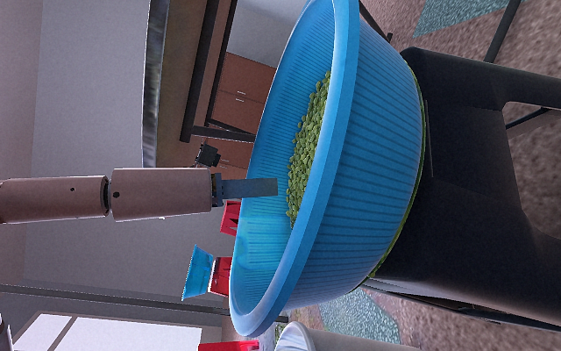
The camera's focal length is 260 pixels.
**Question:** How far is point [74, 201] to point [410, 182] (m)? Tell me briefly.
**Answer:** Measured point to point, point [74, 201] and point [410, 182] are 0.311 m apart.

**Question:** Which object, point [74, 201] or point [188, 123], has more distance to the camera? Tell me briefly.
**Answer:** Checking point [74, 201] against point [188, 123], the farther from the camera turns out to be point [188, 123].

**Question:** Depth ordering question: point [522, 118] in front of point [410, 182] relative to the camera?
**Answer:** No

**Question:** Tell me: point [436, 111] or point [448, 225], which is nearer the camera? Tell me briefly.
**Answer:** In the depth comparison of point [436, 111] and point [448, 225], the closer one is point [448, 225].

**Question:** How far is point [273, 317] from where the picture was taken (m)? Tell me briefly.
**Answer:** The camera is separated from point [273, 317] by 0.202 m.

